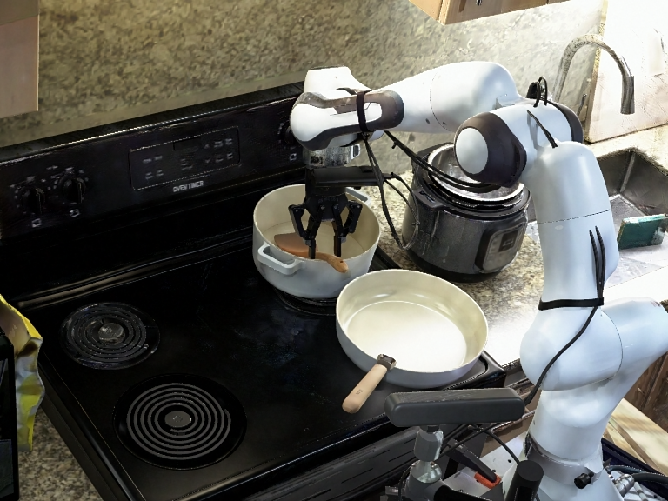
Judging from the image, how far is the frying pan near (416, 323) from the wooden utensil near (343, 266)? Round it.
roughly 22 centimeters
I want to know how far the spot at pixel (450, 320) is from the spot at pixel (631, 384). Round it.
roughly 58 centimeters
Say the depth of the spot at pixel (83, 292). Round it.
roughly 234 centimeters
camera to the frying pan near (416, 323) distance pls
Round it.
roughly 241 centimeters
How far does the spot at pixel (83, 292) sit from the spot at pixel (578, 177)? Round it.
roughly 98 centimeters
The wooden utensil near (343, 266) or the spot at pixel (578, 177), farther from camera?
the wooden utensil near (343, 266)
